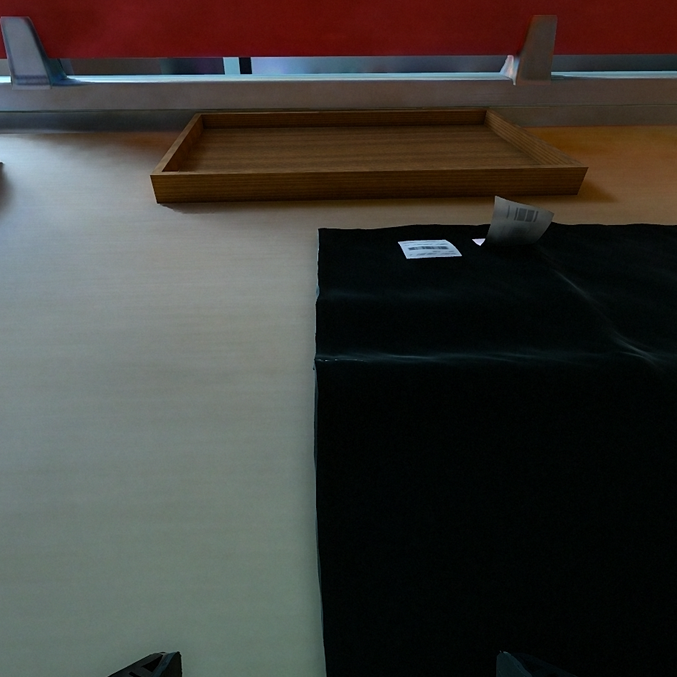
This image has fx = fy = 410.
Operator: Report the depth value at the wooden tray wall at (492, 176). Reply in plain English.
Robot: Close to 37.4 cm.
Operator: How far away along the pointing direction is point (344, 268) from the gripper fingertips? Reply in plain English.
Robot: Point (344, 268): 18.8 cm.
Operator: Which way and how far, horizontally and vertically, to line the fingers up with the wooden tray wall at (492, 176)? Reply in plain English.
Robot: I'd say 15.7 cm to the right and 21.3 cm up.
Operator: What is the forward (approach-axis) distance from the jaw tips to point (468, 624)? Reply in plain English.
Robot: Roughly 2.1 cm.
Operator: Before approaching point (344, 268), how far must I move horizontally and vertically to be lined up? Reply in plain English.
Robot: Translate 1.6 cm to the right and 11.7 cm up.
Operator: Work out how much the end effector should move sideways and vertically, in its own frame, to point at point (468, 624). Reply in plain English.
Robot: The alignment correction needed for point (468, 624) in the gripper frame is 4.0 cm to the right and 1.1 cm down.
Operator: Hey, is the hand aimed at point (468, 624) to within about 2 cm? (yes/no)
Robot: no
